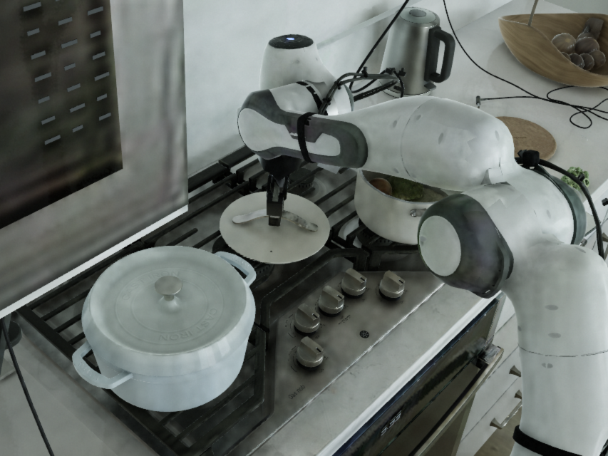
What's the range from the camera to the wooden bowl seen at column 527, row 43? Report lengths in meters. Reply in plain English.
The z-distance from the camera to the wooden bowl seen at column 527, row 43 is 2.08 m.
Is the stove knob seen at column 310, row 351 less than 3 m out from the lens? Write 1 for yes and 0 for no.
1
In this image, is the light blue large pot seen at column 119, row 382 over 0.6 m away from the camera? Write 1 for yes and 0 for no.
1
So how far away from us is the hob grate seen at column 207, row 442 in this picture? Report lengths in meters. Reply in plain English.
The distance from the camera to the hob grate seen at column 207, row 442 is 1.10 m.
